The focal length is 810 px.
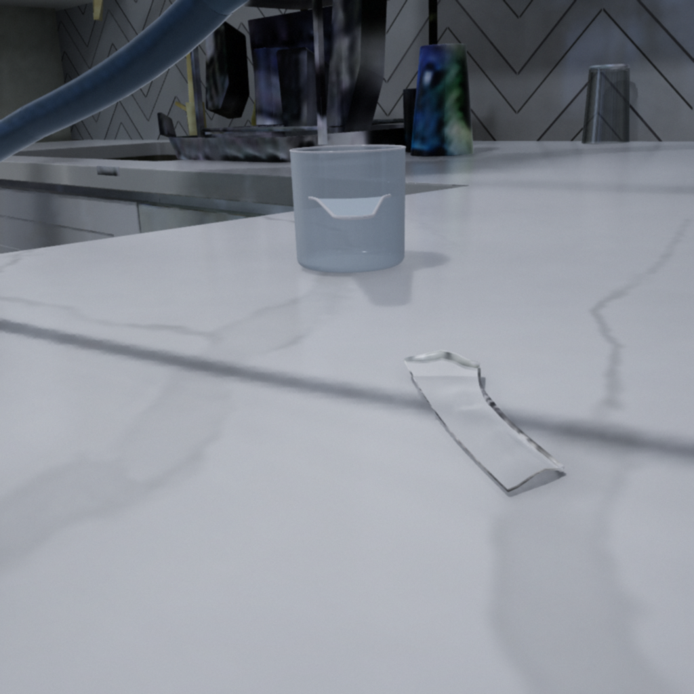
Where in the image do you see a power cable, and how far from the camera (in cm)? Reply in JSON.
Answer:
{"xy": [117, 74], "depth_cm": 16.9}

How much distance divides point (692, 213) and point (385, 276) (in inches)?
9.16

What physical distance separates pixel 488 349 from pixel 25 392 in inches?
4.72

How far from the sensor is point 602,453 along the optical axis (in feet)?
0.50

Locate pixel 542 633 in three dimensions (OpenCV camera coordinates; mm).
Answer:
(25, 36, 102)

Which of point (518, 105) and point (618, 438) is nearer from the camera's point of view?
point (618, 438)

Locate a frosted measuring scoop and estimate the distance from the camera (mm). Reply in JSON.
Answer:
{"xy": [345, 213], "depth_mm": 269}

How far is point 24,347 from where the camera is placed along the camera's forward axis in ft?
0.78

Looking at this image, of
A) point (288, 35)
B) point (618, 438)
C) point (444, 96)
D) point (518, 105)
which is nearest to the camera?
point (618, 438)

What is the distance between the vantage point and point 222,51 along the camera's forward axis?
4.270 feet

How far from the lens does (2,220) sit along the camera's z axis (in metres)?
1.45

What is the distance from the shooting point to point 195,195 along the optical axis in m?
0.95

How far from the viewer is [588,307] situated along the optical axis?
25.9 cm

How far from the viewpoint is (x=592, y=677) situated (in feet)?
0.31

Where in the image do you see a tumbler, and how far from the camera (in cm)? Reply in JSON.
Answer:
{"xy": [606, 112], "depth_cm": 115.2}

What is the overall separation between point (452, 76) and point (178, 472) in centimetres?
94.5

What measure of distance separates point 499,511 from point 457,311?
134 mm

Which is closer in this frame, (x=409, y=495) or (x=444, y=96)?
(x=409, y=495)

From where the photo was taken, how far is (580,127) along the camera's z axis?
127.1 centimetres

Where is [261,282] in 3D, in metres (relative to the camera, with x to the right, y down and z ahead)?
(-0.033, -0.025, 0.315)
